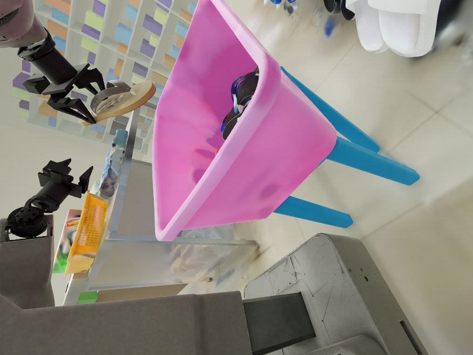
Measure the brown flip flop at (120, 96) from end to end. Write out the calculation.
Real size ≈ 15.9 cm
Edge pixels: (90, 105), (155, 86)
Size in pixels = √((155 - 90)² + (105 - 86)²) = 68 px
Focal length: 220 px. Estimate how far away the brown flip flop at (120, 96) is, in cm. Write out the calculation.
Distance = focal length · real size / size in pixels = 220 · 15.9 / 68 = 51.4 cm
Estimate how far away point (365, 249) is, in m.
0.738
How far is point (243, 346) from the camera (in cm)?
46.7
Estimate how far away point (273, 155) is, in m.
0.370
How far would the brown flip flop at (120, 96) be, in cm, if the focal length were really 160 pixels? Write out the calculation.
Distance = focal length · real size / size in pixels = 160 · 15.9 / 68 = 37.4 cm
